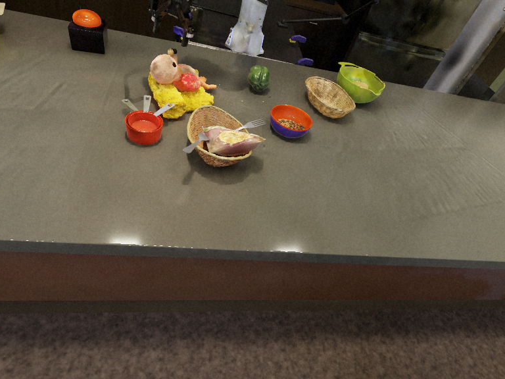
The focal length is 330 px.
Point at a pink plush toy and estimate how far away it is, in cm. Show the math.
Location: (188, 81)
Endpoints: (156, 56), (195, 91)
Size in pixels = √((195 − 156)² + (91 − 56)²) = 52 px
Physical size ≈ 15.3 cm
Depth = focal length × physical size ÷ size in pixels = 330 × 15.3 ÷ 52 = 97.1 cm
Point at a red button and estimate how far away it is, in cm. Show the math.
Location: (94, 35)
Endpoints: (85, 51), (91, 10)
Size in pixels = √((91 − 85)² + (51 − 10)²) = 41 px
Physical size ≈ 12.8 cm
Depth = focal length × physical size ÷ size in pixels = 330 × 12.8 ÷ 41 = 103.0 cm
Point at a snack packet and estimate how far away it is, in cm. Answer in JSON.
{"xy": [243, 141], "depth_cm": 82.5}
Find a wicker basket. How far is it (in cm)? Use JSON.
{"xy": [192, 117], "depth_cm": 88.9}
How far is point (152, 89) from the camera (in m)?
0.990
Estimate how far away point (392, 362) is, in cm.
158.5
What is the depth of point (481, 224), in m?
0.982
